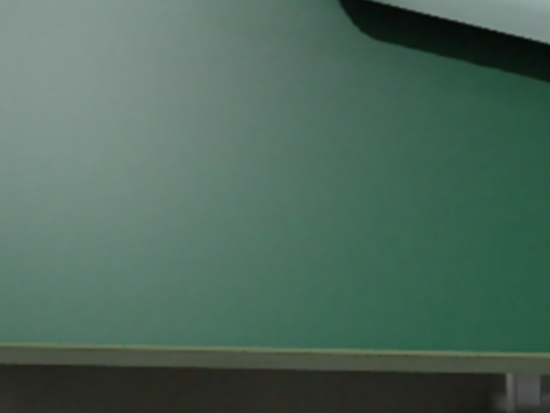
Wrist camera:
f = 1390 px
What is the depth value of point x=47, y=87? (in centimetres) 43.9
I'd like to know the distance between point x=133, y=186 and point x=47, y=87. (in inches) 1.7
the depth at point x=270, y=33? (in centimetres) 44.3
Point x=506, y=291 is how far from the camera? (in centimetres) 41.7
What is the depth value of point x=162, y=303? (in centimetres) 41.8
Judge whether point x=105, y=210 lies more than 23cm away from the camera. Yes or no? yes
